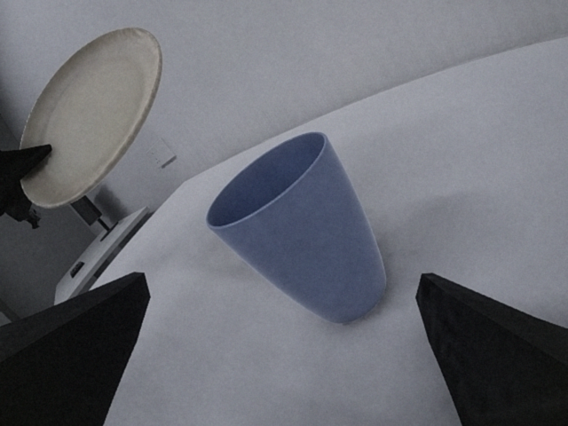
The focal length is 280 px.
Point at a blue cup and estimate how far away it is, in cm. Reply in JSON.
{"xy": [315, 233], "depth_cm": 12.4}
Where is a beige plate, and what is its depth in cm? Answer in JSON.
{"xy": [114, 98], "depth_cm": 21.6}
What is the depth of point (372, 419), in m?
0.113
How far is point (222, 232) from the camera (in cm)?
12.7
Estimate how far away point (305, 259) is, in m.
0.129
